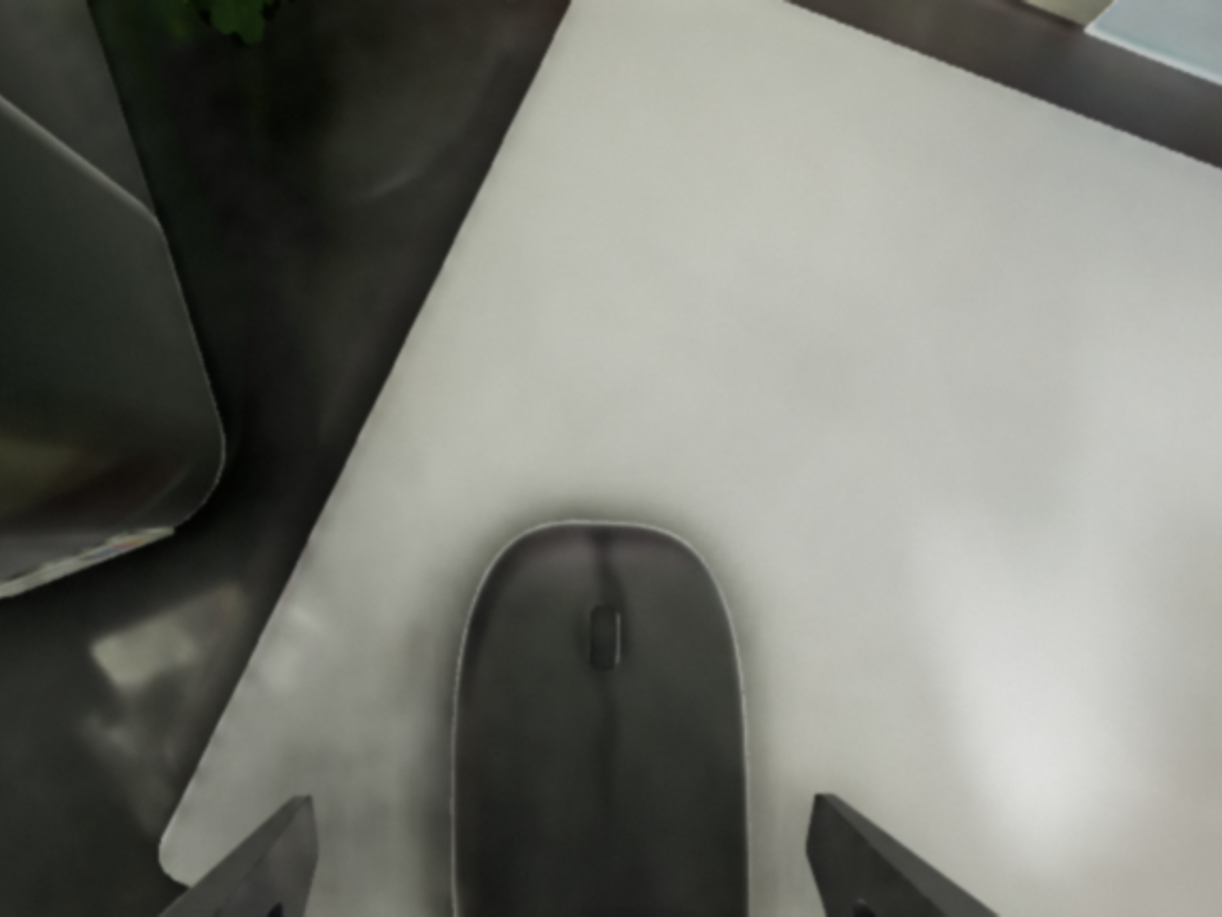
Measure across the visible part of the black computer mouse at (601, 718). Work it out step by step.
Real span ≈ 5.4 cm
Endpoints: (454, 718), (744, 718)
Span in the image = 744 - 454 = 290 px
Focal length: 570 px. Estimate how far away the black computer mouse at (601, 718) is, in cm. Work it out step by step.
Depth = focal length × real span / span in the image = 570 × 5.4 / 290 = 10.6 cm
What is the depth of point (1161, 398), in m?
0.129
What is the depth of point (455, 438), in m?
0.134
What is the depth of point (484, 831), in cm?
10.4
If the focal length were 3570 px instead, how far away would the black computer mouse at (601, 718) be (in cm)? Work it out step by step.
Depth = focal length × real span / span in the image = 3570 × 5.4 / 290 = 66.5 cm
